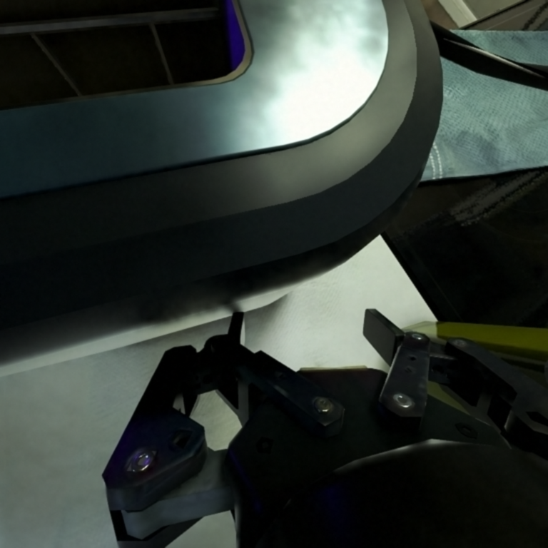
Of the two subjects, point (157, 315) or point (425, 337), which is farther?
point (425, 337)

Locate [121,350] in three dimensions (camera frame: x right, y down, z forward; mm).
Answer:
(-141, 71, 203)

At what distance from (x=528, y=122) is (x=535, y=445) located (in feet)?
1.442

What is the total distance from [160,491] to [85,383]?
0.204 m

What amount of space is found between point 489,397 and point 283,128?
12.6cm

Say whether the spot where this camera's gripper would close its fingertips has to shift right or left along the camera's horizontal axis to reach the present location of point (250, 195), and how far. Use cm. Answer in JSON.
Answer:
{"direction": "left", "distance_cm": 2.5}

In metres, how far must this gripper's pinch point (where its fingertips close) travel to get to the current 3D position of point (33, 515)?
0.270

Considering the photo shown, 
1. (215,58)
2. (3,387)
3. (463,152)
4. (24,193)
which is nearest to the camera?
(24,193)

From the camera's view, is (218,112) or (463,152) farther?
(463,152)

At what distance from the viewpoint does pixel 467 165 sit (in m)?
0.275

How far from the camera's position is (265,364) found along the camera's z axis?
0.281 ft

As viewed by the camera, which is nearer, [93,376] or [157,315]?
[157,315]

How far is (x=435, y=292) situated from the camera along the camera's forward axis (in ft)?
0.813

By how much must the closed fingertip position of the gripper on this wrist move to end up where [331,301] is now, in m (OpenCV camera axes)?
(0.040, -0.003, 0.063)

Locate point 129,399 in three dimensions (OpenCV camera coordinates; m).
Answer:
(-0.130, 0.113, 0.198)

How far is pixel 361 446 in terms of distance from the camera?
0.062 m

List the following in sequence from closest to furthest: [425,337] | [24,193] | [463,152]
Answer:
1. [24,193]
2. [425,337]
3. [463,152]

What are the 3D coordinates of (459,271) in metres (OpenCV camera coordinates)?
(0.215, -0.003, 0.256)

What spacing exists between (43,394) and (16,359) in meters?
0.229

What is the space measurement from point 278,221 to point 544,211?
0.431 meters

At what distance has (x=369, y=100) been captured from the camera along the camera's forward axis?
0.147ft

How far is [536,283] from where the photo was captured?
0.265 metres

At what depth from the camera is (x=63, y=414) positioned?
0.191 metres

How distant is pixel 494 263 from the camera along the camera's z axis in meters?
0.263

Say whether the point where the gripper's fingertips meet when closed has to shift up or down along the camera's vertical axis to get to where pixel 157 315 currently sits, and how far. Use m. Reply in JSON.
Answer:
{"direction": "up", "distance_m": 0.024}

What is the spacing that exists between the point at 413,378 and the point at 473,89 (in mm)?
421

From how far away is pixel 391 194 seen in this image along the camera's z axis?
0.045 metres
